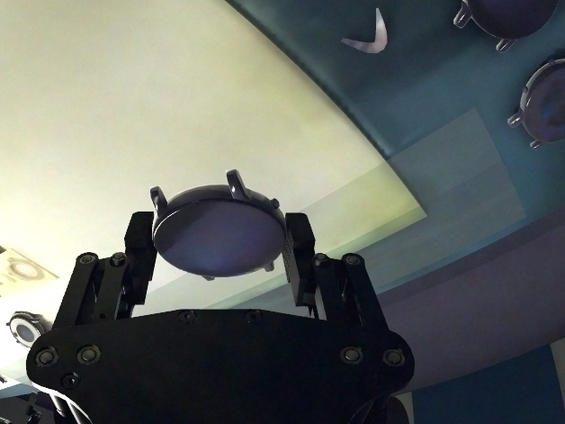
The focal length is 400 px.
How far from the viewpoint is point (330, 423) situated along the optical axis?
72 millimetres

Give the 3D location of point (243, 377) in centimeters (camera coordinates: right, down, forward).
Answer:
(-0.7, 3.5, 8.0)

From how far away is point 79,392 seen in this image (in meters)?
0.070

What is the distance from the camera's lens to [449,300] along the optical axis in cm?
186.2

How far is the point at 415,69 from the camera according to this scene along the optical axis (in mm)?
170

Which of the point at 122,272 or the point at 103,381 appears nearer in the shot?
the point at 103,381

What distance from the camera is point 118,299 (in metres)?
0.100

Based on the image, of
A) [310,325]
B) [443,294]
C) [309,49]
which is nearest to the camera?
[310,325]

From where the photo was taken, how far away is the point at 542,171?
21.6 centimetres

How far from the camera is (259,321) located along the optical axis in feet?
0.311

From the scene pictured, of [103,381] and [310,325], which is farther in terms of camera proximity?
[310,325]

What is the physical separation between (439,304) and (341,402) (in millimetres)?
2024

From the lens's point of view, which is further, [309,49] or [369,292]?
[309,49]

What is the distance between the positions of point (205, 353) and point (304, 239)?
2.31 inches

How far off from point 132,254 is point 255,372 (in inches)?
2.46

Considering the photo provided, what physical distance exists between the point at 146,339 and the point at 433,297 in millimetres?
1948

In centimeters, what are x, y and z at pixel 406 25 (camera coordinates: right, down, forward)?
(5.5, -7.8, 15.4)

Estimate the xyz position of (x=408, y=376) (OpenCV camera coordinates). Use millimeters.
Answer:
(29, 37, 83)

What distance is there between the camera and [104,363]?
3.05 inches

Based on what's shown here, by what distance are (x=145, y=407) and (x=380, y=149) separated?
172 millimetres

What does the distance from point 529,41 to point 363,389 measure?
171 mm

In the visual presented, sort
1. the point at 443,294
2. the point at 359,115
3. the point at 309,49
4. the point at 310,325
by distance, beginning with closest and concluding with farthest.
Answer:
the point at 310,325 → the point at 309,49 → the point at 359,115 → the point at 443,294

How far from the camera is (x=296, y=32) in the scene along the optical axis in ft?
0.518
